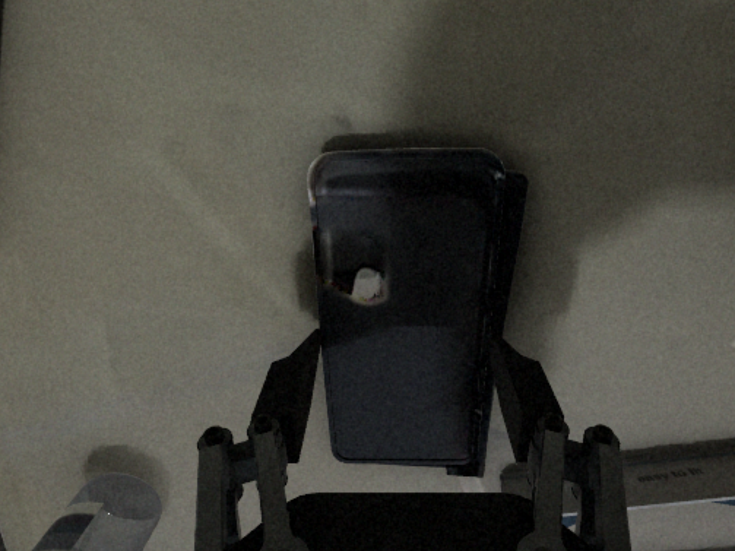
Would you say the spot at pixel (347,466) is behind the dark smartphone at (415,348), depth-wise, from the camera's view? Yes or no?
Yes

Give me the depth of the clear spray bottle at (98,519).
Approx. 229 mm

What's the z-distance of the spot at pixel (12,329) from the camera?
Approx. 219 mm

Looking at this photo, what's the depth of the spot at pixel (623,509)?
Approx. 92 mm

